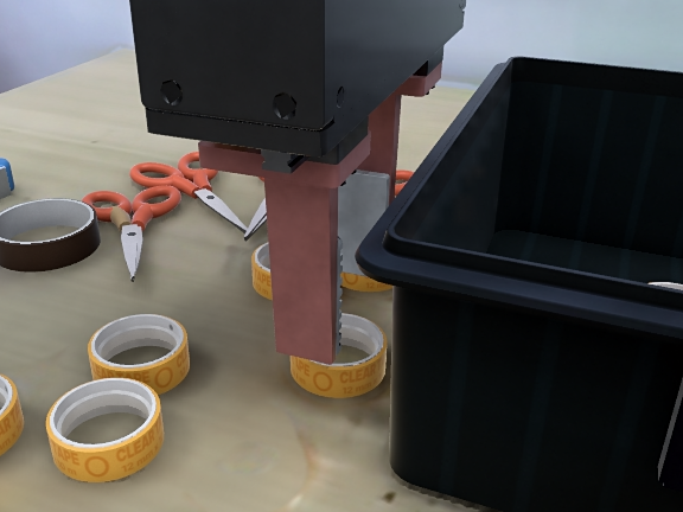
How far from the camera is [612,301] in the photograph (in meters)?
0.17

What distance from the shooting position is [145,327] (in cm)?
27.6

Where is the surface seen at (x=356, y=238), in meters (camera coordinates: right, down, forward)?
(0.005, -0.006, 0.272)

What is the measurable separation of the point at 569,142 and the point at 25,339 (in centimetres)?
24.5

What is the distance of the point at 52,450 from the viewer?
0.22m

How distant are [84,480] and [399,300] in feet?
0.36

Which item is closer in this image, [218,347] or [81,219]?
[218,347]

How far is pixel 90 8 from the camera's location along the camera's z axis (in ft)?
2.19

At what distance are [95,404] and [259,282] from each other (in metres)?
0.09

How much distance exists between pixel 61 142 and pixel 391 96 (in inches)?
11.56

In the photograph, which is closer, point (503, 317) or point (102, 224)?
point (503, 317)

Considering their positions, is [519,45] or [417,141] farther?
[519,45]

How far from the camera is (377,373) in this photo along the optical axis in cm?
26.1

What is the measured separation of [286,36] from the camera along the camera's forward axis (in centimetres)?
14.6

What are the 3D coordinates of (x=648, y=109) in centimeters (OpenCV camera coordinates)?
(13.0, -6.2, 32.3)

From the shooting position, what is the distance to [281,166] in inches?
6.36

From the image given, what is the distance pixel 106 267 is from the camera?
0.33m
